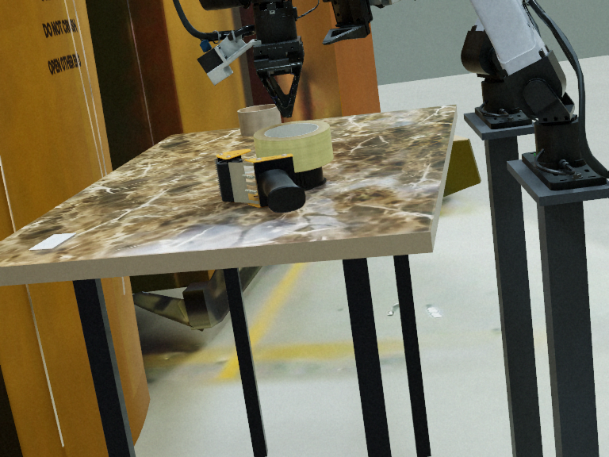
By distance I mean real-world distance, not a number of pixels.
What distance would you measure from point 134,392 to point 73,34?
860mm

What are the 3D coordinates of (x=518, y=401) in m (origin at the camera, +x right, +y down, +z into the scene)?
(0.404, 0.325, 1.865)

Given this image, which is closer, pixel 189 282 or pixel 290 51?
pixel 290 51

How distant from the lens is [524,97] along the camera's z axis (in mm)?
1257

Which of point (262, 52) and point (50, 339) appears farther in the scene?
point (50, 339)

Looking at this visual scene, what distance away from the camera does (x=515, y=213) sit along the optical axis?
1.771m

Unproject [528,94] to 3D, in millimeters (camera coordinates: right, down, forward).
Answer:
(283, -170, 1254)

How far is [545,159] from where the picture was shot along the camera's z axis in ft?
4.237

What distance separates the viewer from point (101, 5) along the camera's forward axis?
274.0cm

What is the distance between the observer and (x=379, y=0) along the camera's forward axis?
150.6 cm

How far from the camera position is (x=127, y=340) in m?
2.395

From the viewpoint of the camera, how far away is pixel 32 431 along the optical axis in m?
1.890

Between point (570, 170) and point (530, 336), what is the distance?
0.666 m

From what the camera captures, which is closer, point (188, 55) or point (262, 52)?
point (262, 52)

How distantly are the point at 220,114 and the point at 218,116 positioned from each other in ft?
0.066

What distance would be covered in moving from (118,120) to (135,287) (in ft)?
1.634

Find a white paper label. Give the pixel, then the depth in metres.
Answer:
(52, 242), 1.318 metres

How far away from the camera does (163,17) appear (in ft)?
9.005
